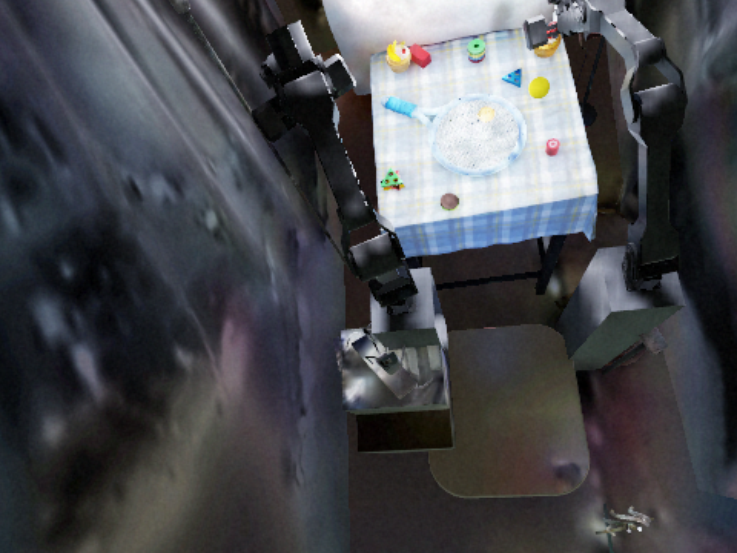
Need the closer of the spot at pixel x=662, y=203 and the blue racket at x=441, y=111 to the camera. Return JSON.

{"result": "spot at pixel x=662, y=203"}

Need the closer of the spot at pixel x=398, y=294 and the spot at pixel x=530, y=231 to the camera. Return JSON.

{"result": "spot at pixel x=398, y=294"}

Next, the distance between the spot at pixel x=398, y=294 and the blue racket at x=441, y=111. I need it in metres. Return JSON.

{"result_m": 0.50}

Work out how far the spot at pixel x=492, y=89 is from the camera's viewpoint. I need it in metres. Return JSON.

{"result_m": 1.24}

Estimate the camera's range to the spot at pixel x=372, y=56. I need it in metres. Return JSON.

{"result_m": 1.36}

What's the distance to the spot at pixel x=390, y=108 from the camera position in metres? Return JSON.

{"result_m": 1.26}

Where along the depth axis is the spot at pixel x=424, y=92, counting from the camera in metres? Return JSON.

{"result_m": 1.28}

